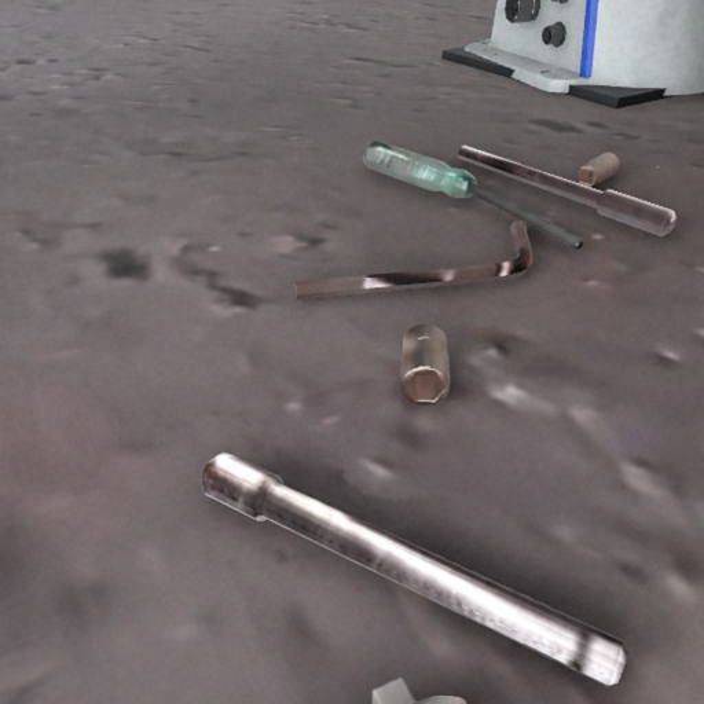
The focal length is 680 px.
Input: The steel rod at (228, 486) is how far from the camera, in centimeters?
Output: 16.7 centimeters
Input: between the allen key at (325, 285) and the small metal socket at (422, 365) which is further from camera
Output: The allen key
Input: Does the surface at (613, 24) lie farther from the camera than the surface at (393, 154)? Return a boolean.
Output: True
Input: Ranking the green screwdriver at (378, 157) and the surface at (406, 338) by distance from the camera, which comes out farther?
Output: The green screwdriver at (378, 157)
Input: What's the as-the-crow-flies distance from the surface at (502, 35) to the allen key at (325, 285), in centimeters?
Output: 43.7 centimeters
